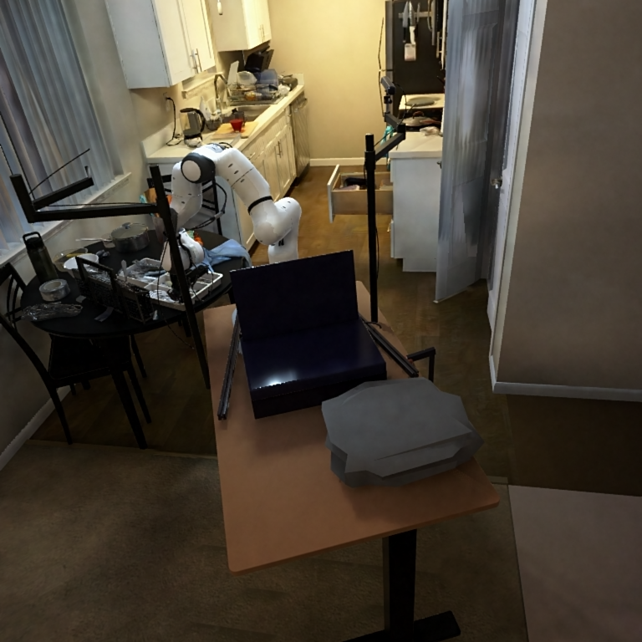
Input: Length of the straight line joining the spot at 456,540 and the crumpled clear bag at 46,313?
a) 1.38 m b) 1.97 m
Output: b
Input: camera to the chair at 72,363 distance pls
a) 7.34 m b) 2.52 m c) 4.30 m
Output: b
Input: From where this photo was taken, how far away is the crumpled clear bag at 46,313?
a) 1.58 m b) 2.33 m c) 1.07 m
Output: b
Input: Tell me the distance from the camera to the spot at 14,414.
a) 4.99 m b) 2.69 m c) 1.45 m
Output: b
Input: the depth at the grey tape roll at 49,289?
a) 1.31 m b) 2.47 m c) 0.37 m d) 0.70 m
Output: b
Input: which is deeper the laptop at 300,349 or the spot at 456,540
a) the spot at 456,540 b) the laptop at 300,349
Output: a
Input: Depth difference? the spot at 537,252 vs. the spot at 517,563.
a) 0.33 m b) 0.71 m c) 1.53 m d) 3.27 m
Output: a
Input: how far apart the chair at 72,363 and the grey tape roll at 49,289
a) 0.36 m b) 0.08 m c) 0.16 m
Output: a
